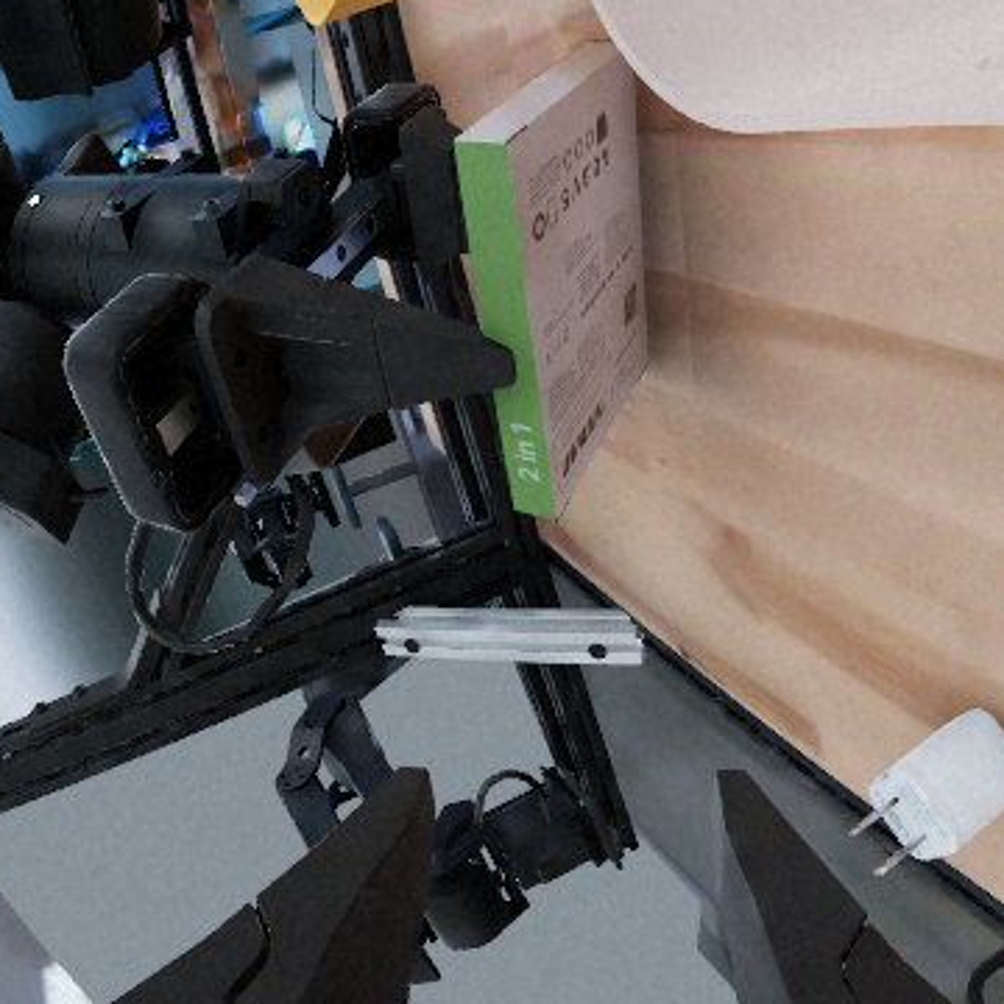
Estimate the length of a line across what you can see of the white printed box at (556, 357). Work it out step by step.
True size ≈ 12.1 cm
Edges: (542, 75), (564, 510)
Apparent size = sqrt((564 - 542)^2 + (510 - 75)^2) = 436 px
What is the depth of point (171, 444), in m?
0.212
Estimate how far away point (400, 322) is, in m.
0.222
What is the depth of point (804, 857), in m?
0.091
